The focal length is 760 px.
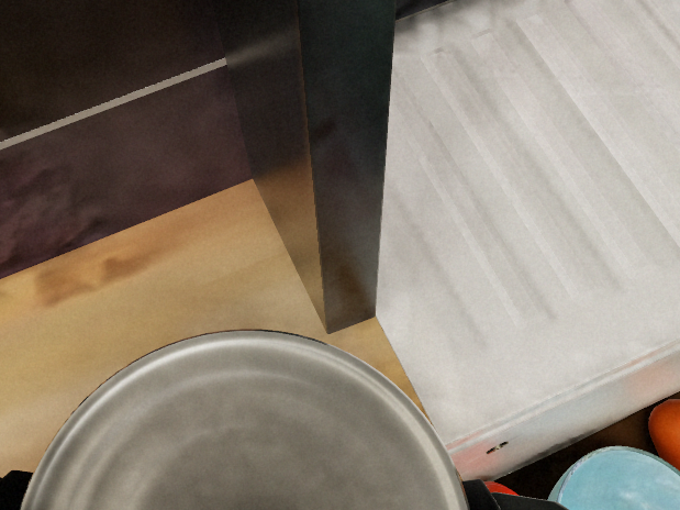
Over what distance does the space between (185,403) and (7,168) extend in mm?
104

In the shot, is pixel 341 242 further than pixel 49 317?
No

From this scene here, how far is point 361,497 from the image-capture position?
71 millimetres

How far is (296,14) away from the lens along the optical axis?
0.090 m

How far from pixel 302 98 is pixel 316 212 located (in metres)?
0.028

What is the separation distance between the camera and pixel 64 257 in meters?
0.190

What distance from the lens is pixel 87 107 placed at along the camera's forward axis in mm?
151

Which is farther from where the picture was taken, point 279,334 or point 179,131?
point 179,131

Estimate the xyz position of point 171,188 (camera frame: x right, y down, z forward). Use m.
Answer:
(-0.042, -0.016, 0.187)

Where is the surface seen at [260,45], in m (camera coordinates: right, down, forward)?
(-0.012, -0.032, 0.117)

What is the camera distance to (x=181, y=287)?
0.186 m

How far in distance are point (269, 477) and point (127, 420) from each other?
0.015m

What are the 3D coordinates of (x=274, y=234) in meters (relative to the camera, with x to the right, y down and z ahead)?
(-0.017, -0.005, 0.191)

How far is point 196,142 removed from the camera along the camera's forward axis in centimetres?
17.6

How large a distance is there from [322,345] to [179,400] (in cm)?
1.5

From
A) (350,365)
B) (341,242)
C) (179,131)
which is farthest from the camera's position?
(179,131)

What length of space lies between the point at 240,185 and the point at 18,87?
6.9 cm

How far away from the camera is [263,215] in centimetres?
19.4

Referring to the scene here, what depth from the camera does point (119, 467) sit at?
0.071 meters

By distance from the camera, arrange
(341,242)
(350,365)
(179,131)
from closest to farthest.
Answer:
(350,365) → (341,242) → (179,131)

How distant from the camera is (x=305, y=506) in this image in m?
0.071

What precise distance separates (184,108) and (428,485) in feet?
0.377

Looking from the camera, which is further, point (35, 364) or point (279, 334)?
point (35, 364)
